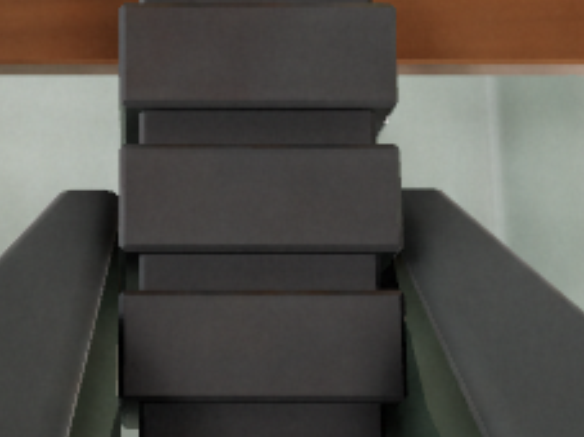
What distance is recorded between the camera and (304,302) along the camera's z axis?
0.079 meters

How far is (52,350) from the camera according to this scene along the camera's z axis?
73mm

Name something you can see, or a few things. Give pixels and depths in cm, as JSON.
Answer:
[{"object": "black utensil", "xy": [245, 240], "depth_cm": 8.0}]

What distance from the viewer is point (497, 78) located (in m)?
0.210

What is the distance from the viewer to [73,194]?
8.5 cm

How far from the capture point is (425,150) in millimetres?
209
